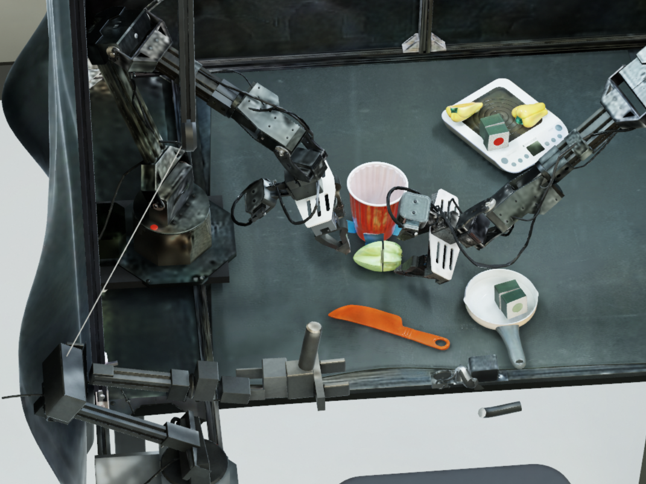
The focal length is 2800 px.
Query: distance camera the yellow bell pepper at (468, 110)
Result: 4.73 meters
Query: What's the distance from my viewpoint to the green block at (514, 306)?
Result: 4.47 meters
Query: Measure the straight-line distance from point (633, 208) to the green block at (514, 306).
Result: 0.33 meters
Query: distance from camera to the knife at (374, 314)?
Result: 4.49 meters
